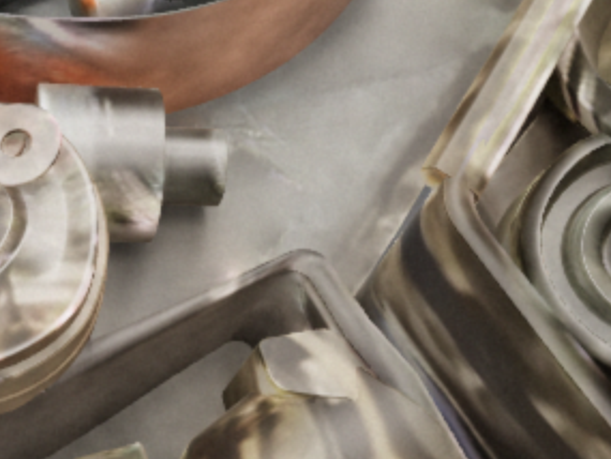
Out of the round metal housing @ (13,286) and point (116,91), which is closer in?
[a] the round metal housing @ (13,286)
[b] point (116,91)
a
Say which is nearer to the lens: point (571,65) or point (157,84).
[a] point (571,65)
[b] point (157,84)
a
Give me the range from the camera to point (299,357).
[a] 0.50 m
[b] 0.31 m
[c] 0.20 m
b
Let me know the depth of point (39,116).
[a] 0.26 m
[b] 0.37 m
a
